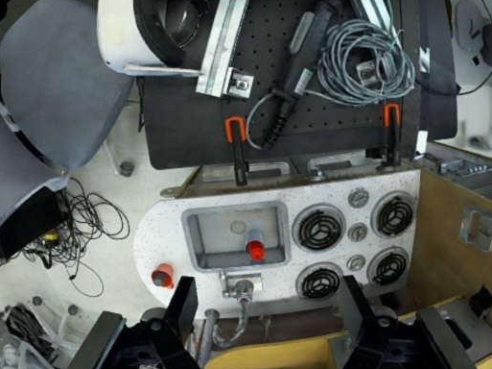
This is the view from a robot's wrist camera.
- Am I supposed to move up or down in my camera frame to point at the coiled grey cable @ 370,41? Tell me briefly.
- Up, in the camera frame.
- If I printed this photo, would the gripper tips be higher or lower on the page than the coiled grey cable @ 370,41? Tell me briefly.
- The gripper tips are lower in the photo.
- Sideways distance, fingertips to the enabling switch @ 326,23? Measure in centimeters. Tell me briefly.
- Estimate: 9 centimeters right.
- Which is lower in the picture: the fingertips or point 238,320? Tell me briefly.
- In the picture, point 238,320 appears lower than the fingertips.
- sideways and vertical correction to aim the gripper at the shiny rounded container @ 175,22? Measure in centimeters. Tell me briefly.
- 13 centimeters left and 21 centimeters up, then it's aligned.
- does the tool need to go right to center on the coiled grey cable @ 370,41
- yes
